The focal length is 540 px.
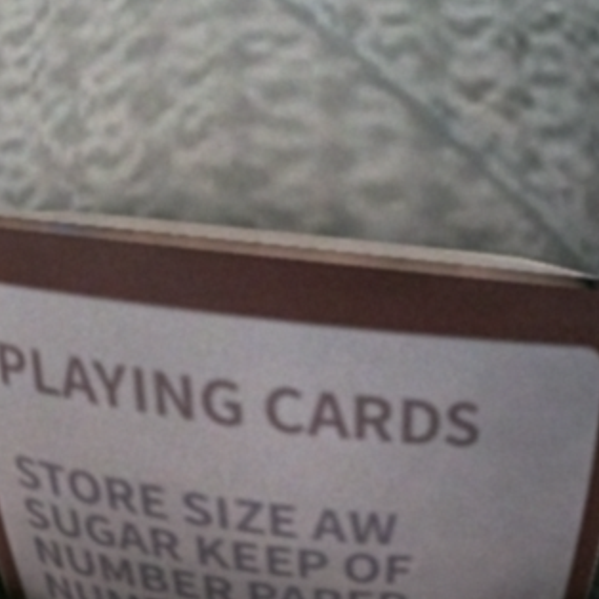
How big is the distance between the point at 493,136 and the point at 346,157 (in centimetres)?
1.8

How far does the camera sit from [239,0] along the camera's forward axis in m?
0.060

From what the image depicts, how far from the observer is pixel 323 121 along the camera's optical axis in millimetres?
62

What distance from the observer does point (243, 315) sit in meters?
0.040

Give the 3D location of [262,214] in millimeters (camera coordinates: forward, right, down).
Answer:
(64, -4, -10)

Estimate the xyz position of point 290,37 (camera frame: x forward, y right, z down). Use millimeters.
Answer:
(60, -1, -32)

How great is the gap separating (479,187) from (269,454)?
0.041 m

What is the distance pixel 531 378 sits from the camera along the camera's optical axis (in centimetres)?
3.9

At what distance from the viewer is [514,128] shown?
61 millimetres

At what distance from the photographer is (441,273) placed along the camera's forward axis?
0.128 feet

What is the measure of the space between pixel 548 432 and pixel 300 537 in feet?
0.072

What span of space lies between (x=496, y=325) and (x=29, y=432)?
39 mm

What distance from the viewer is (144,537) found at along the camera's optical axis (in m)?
0.043

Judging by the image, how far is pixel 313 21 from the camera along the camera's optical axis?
60 mm

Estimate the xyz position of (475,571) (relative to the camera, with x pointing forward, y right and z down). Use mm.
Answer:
(42, 15, 24)

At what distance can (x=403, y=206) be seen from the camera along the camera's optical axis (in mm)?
63

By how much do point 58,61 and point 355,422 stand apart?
5.8cm
